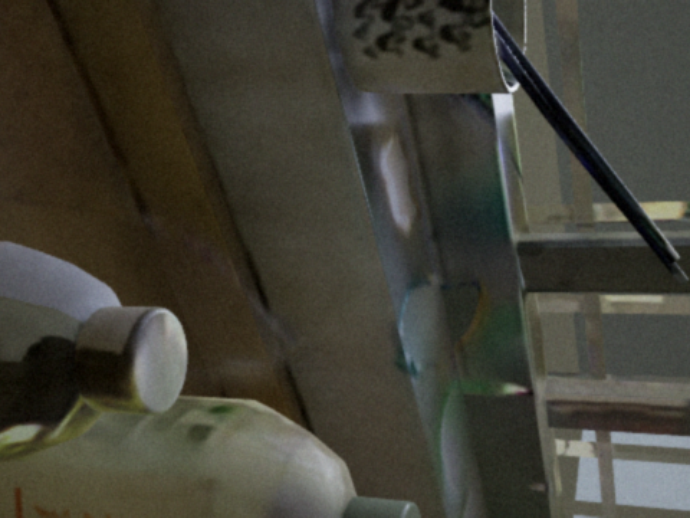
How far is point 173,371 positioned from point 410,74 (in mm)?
238

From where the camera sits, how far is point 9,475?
38.5 centimetres

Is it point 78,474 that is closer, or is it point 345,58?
point 78,474

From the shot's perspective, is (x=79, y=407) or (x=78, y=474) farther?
(x=78, y=474)

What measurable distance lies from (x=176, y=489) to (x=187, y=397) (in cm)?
5.5

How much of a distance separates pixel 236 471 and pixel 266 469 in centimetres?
1.2

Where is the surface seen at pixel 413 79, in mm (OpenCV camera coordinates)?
(36, -95, 484)

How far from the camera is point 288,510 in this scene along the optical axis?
13.87 inches

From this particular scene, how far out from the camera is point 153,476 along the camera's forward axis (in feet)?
1.185

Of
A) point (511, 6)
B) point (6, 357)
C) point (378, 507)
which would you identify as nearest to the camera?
point (6, 357)

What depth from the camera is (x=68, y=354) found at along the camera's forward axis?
29.3 centimetres

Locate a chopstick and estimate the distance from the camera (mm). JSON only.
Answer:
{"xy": [613, 179], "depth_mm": 458}

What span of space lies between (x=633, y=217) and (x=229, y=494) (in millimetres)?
250

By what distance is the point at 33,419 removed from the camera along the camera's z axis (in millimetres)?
291

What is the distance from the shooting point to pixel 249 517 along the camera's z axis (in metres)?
0.351

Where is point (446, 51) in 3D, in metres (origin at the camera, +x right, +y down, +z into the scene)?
(0.051, -0.105, 0.460)

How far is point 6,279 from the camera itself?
0.310 metres

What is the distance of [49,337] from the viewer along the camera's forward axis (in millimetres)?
292
